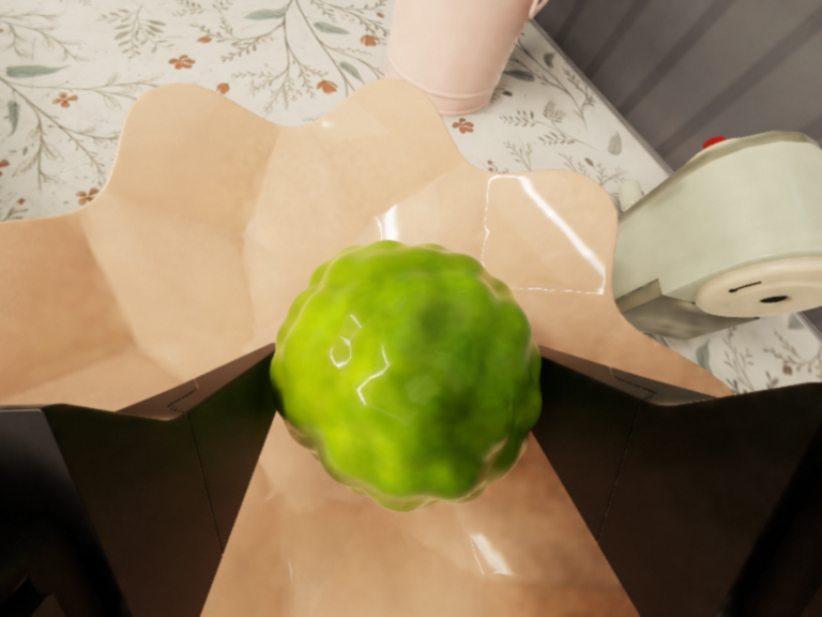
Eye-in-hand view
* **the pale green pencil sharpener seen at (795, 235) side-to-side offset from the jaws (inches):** right 6.0
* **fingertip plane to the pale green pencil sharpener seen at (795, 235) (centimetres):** 1.9
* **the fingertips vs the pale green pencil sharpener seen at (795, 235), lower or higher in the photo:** lower
